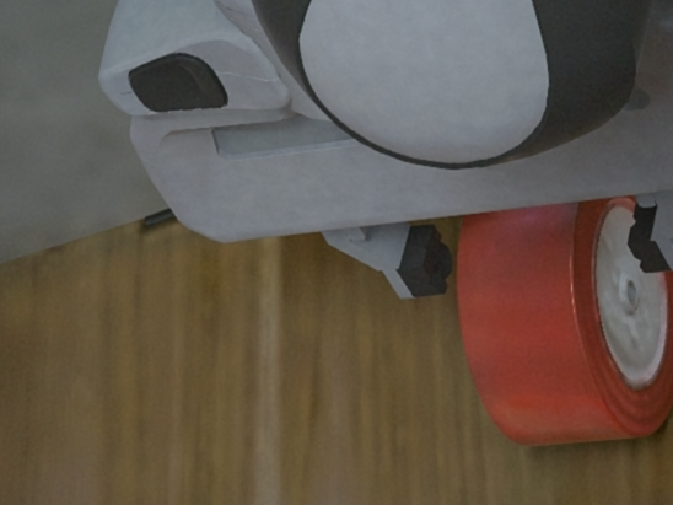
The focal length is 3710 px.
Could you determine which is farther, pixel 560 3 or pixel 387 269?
pixel 387 269

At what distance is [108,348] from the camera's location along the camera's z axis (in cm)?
133.8

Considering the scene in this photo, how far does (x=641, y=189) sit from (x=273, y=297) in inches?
9.51

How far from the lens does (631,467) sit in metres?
1.20

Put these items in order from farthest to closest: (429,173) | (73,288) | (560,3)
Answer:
(73,288), (429,173), (560,3)

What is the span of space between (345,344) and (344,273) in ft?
0.11

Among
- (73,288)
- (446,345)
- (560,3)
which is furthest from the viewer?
(73,288)

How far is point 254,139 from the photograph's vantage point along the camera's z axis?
3.722 feet

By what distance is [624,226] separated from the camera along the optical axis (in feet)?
3.89

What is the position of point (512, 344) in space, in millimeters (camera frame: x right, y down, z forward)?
(55, 29, 1152)

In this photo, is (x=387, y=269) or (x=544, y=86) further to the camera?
(x=387, y=269)

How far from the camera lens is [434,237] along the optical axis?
118.6 cm

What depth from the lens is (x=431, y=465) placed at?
1.23m

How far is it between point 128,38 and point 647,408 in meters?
0.21

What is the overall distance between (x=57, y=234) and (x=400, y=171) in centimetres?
28.5

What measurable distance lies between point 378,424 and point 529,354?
0.12m

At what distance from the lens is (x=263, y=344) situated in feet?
4.28

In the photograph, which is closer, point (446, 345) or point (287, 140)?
point (287, 140)

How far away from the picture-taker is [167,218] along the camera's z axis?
1.37m

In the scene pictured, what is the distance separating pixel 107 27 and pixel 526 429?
0.777 feet

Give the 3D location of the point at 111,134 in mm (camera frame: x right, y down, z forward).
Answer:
(-82, -43, 1345)

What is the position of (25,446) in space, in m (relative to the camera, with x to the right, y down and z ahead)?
(-0.111, 0.069, 1.323)

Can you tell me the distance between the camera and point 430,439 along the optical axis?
1242 millimetres
